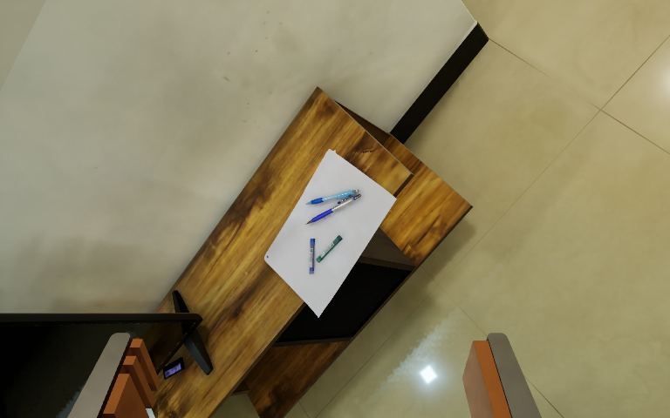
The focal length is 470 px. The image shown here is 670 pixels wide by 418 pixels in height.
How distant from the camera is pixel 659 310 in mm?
1021

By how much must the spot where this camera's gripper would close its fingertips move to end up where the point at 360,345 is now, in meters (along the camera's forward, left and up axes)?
(1.321, -0.083, -0.377)

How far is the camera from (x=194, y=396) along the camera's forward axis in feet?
3.793

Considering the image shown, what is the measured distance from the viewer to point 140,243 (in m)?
1.120

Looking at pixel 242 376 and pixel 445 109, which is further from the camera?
pixel 445 109

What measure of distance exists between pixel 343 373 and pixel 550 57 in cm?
106.8

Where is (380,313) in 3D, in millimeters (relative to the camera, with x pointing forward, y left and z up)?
(1404, -135, -308)

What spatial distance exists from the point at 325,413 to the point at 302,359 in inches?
7.71

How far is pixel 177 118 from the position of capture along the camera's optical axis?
37.57 inches

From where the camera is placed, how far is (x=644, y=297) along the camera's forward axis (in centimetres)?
104.0

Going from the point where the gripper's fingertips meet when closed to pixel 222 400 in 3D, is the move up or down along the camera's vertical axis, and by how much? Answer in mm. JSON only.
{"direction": "down", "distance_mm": 413}

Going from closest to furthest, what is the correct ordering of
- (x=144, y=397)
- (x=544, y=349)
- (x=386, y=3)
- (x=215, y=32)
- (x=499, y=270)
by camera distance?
(x=144, y=397), (x=215, y=32), (x=386, y=3), (x=544, y=349), (x=499, y=270)

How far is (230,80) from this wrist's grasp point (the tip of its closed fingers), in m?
0.935

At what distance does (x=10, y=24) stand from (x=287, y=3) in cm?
46.5

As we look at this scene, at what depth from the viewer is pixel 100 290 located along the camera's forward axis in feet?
3.766

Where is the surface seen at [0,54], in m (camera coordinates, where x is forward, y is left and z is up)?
(0.708, 0.499, 0.231)

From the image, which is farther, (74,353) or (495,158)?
(495,158)

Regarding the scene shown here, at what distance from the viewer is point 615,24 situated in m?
1.173

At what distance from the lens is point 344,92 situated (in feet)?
3.857

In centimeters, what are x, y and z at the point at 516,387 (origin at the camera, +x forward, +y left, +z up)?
(8.9, -3.4, -3.3)

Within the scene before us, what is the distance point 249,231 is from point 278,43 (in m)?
0.441

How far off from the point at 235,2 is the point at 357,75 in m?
0.383

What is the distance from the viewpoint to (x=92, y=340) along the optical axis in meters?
0.949

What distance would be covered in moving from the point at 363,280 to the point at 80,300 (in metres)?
0.677

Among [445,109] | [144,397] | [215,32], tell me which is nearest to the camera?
[144,397]

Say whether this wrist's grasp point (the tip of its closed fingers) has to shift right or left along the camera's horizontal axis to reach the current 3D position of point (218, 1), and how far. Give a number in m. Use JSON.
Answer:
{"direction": "left", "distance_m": 0.201}
